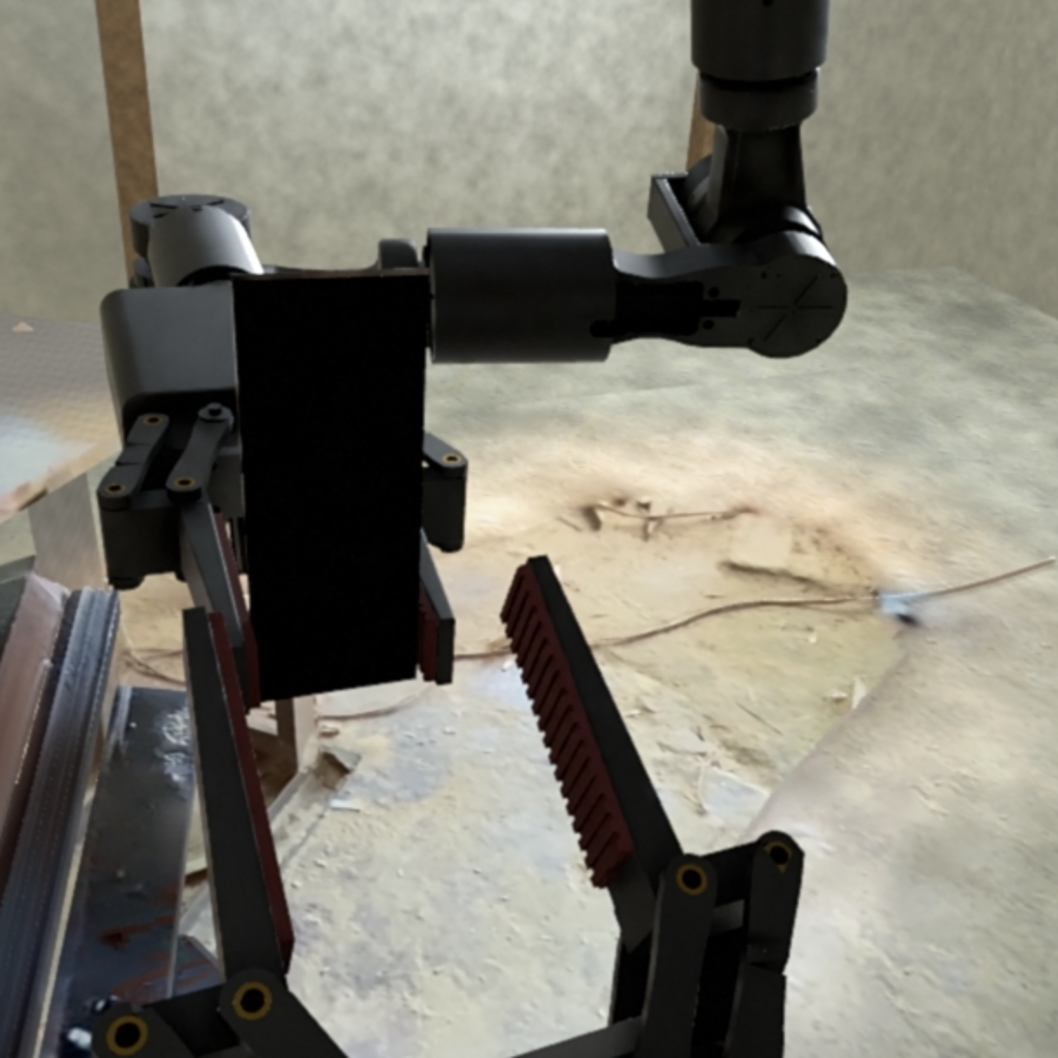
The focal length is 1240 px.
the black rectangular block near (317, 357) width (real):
4.5cm
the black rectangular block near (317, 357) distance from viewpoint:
29.3cm
